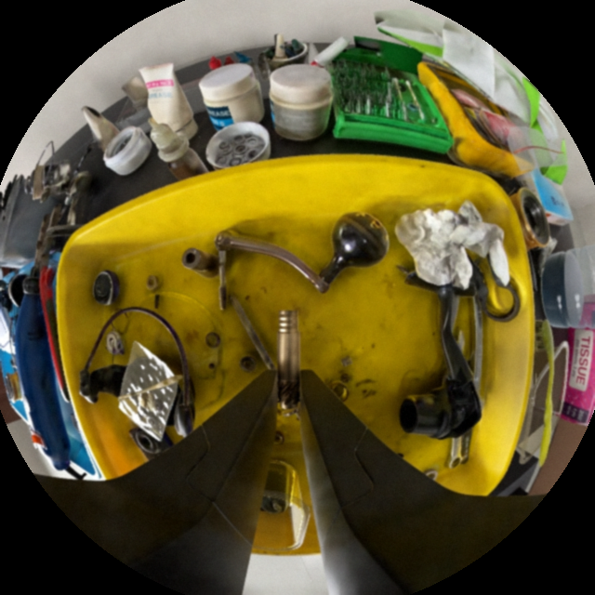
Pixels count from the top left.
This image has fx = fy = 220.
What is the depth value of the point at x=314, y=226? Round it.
14 centimeters.
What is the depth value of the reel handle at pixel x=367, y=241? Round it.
10 centimeters.
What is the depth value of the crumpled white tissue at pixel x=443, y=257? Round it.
11 centimeters.
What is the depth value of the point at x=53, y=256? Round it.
12 centimeters.
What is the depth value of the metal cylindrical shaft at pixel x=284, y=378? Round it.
7 centimeters.
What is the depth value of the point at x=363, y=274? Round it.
14 centimeters.
